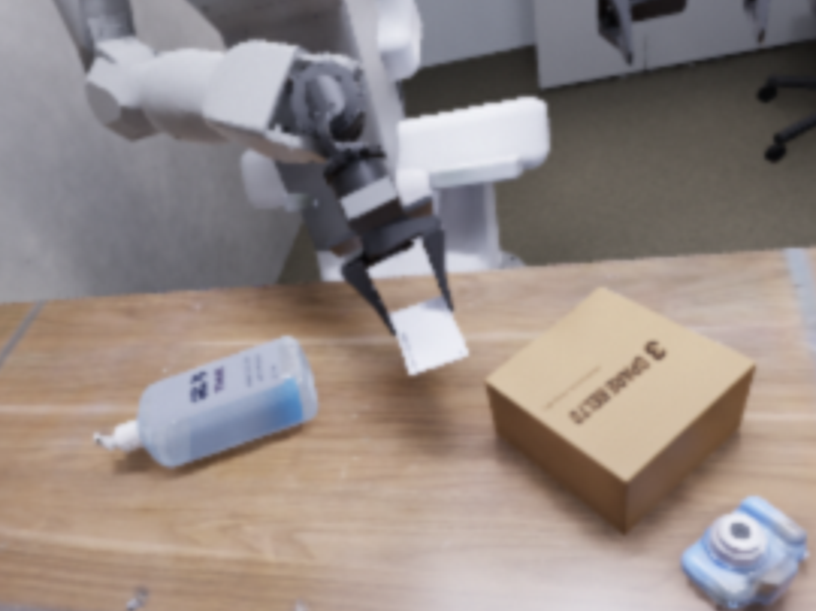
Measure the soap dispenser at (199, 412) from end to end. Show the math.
Real span ≈ 19.3 cm
Edge pixels: (139, 434), (310, 373)
Span in the image = √((310 - 139)² + (434 - 373)²) = 182 px
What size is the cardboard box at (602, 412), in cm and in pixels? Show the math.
Real span ≈ 17.3 cm
Edge pixels: (541, 470), (690, 330)
Span in the image = √((690 - 541)² + (470 - 330)²) = 204 px
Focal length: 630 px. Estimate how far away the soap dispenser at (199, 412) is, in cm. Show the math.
Distance from the camera = focal length · real span / span in the image = 630 · 19.3 / 182 = 66.8 cm
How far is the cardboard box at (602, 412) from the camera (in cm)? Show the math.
Distance from the camera = focal length · real span / span in the image = 630 · 17.3 / 204 = 53.4 cm
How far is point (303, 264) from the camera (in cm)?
237.1
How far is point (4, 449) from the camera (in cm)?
82.1
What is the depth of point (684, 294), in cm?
67.0
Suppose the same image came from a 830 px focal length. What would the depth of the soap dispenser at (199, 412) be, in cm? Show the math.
Distance from the camera = focal length · real span / span in the image = 830 · 19.3 / 182 = 88.0 cm
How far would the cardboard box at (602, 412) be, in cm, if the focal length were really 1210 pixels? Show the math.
Distance from the camera = focal length · real span / span in the image = 1210 · 17.3 / 204 = 102.6 cm
